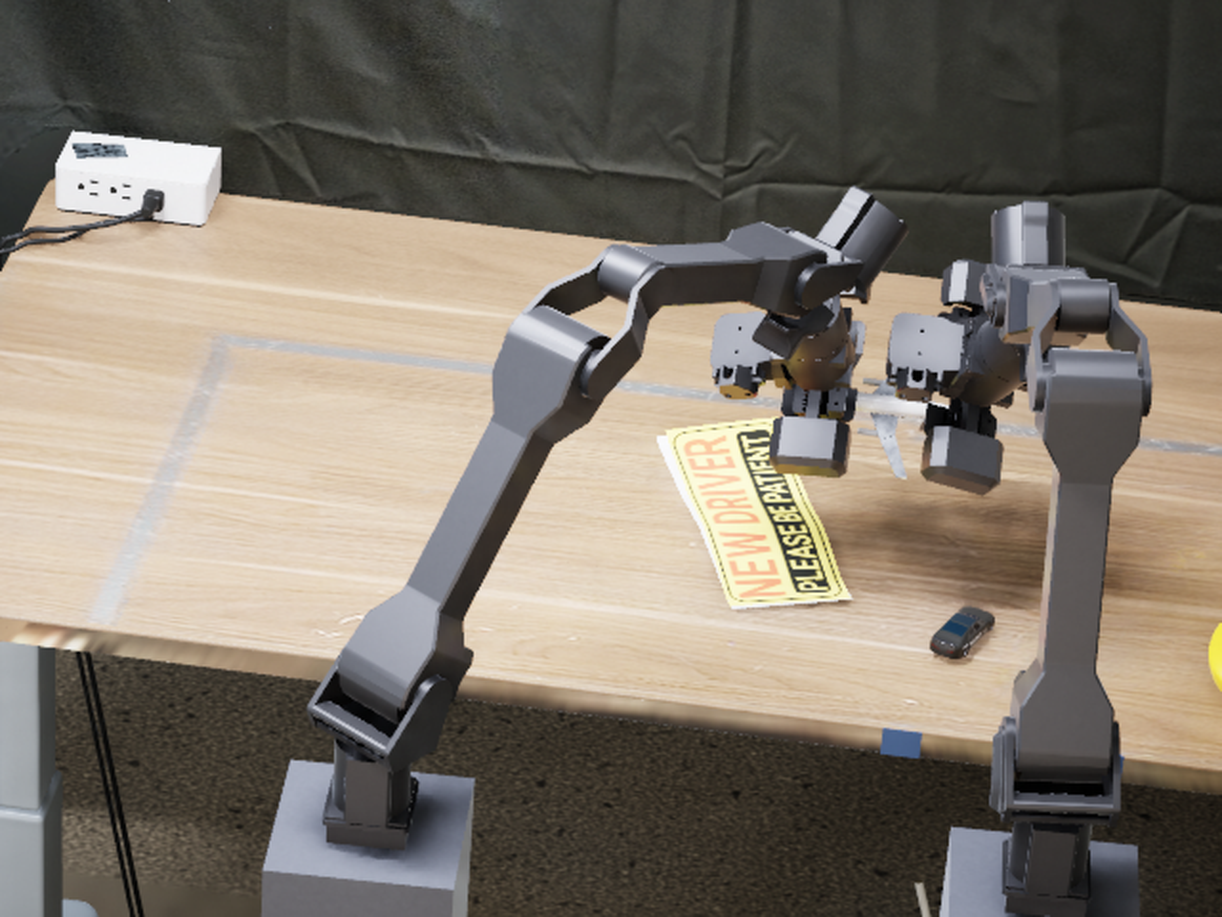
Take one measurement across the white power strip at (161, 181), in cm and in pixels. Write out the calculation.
Physical size ≈ 15.2 cm
Edge pixels: (55, 170), (219, 188)
Apparent size = √((219 - 55)² + (188 - 170)²) = 165 px
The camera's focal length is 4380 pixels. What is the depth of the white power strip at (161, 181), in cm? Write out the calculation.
Depth = focal length × physical size / apparent size = 4380 × 15.2 / 165 = 403.5 cm
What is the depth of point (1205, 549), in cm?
364.4
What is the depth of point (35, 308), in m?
3.86
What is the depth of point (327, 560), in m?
3.54
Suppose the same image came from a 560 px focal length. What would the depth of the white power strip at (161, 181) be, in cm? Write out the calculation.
Depth = focal length × physical size / apparent size = 560 × 15.2 / 165 = 51.6 cm
